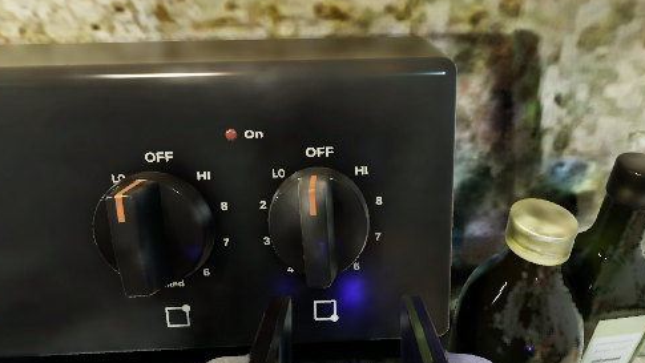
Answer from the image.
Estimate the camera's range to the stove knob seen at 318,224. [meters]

0.167

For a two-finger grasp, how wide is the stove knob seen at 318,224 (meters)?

0.048

